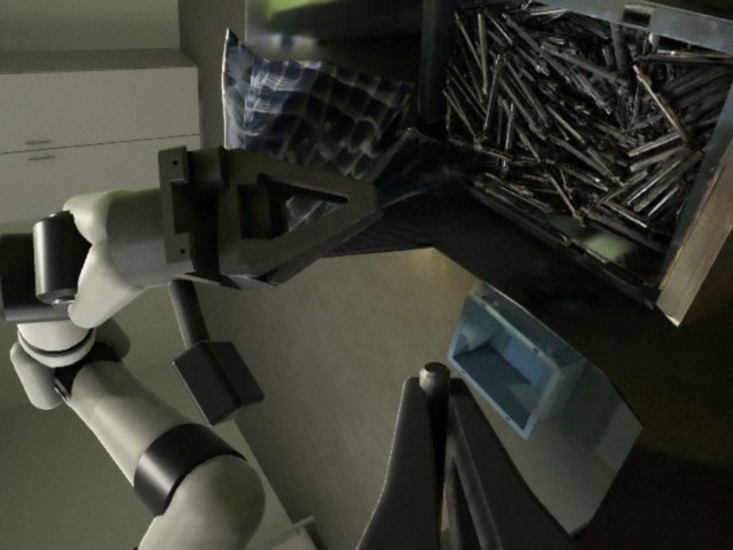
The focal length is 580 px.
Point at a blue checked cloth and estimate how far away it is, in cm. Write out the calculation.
Pixel: (329, 117)
Edge pixels: (222, 92), (476, 169)
Span in pixels = √((476 − 222)² + (169 − 92)²) = 265 px
Physical span ≈ 25.2 cm
Distance from the camera = focal length × physical span ÷ span in pixels = 580 × 25.2 ÷ 265 = 55.2 cm
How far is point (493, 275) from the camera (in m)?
0.473
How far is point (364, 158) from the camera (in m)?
0.548
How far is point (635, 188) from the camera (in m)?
0.455
